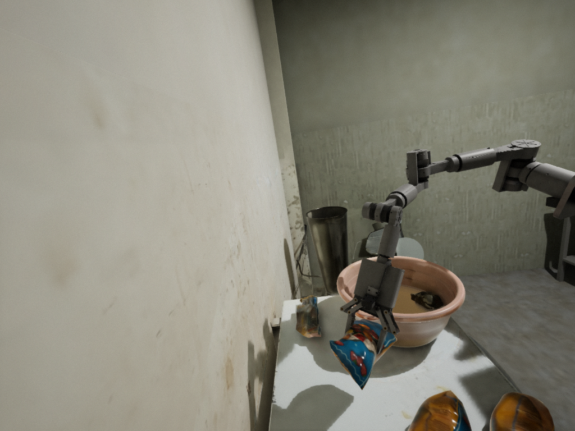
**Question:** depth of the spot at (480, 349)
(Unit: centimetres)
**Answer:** Roughly 77.5 cm.

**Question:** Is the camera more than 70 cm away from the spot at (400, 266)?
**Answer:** yes

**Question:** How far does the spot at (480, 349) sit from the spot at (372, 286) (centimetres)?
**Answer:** Close to 48.1 cm.

